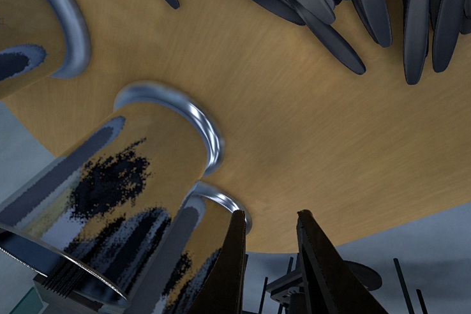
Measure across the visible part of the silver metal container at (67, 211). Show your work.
Physical span ≈ 21.6 cm
Edges: (43, 276), (167, 84)
Span in the image = √((167 - 43)² + (276 - 84)²) = 229 px
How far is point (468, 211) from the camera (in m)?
1.199
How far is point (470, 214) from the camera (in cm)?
120.4
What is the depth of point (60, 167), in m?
0.192
